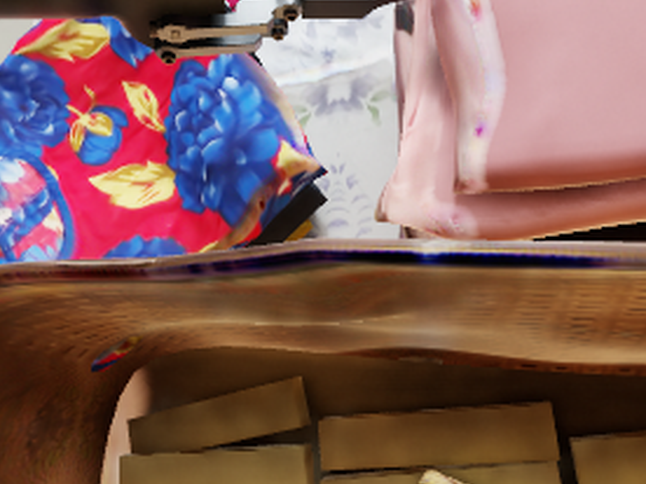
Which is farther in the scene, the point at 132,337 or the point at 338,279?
the point at 132,337

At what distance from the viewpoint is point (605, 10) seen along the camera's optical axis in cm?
18.5

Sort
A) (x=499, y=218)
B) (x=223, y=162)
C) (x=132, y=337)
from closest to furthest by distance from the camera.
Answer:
(x=499, y=218) < (x=223, y=162) < (x=132, y=337)

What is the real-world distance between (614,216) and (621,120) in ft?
0.12

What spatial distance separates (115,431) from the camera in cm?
36.8

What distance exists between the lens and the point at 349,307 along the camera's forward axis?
9.21 inches

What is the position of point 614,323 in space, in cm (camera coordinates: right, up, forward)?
(14.3, -4.0, 23.9)

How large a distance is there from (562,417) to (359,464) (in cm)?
11.6

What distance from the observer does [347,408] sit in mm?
313

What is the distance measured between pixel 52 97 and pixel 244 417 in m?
0.28

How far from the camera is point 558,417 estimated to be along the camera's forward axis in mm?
270

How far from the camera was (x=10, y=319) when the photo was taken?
0.28 m

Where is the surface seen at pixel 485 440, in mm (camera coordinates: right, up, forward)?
(89, -107, 270)

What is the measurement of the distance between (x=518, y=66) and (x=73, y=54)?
0.34 m

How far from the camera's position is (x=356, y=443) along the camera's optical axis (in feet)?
0.97

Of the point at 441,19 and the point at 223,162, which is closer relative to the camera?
the point at 441,19

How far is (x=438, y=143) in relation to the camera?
0.21m
